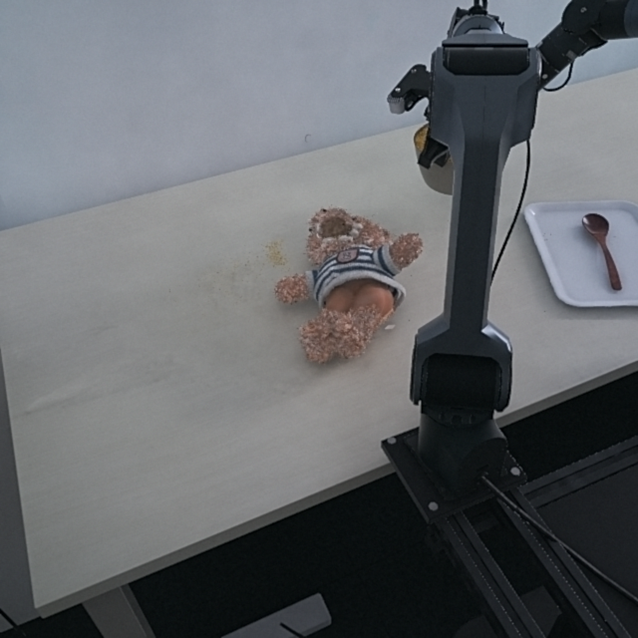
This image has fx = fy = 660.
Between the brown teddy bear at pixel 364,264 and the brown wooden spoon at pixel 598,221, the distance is 44.9cm.
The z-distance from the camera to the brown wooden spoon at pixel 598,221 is 110.1cm.
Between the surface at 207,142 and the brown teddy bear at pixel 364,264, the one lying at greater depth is the surface at 207,142.
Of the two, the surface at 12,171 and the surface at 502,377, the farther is the surface at 12,171.
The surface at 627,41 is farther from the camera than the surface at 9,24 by 52.2cm.
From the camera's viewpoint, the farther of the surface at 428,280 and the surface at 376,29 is the surface at 376,29.
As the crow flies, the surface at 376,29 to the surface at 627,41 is 65.8cm.
